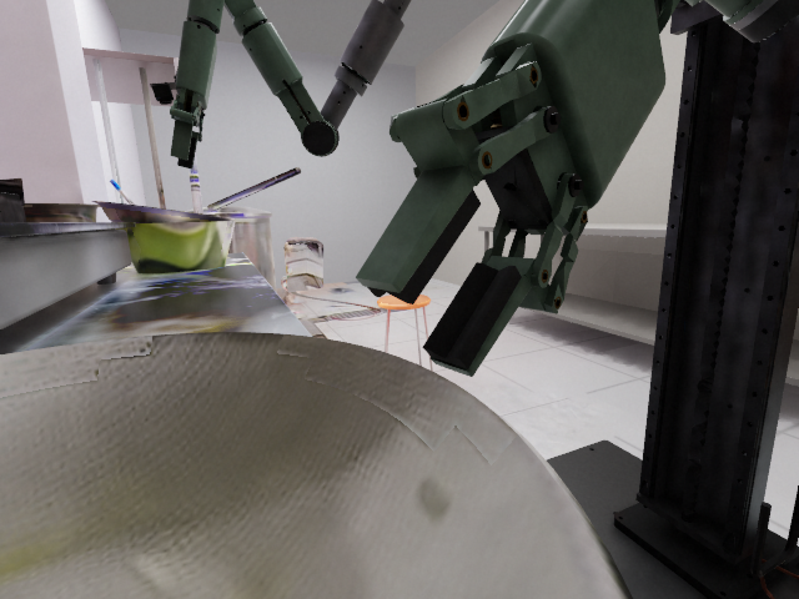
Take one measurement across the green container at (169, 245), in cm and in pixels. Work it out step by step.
Real span: about 10.5 cm
Edges: (174, 222), (176, 271)
Span in the image = sqrt((176 - 174)^2 + (271 - 222)^2) = 49 px
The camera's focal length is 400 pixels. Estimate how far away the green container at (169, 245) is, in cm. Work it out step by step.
Distance from the camera = focal length * real span / span in the image = 400 * 10.5 / 49 = 85.7 cm
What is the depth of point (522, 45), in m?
0.161
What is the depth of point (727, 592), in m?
0.524
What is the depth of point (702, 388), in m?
0.552
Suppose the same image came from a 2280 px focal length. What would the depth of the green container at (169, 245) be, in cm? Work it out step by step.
Distance from the camera = focal length * real span / span in the image = 2280 * 10.5 / 49 = 488.6 cm
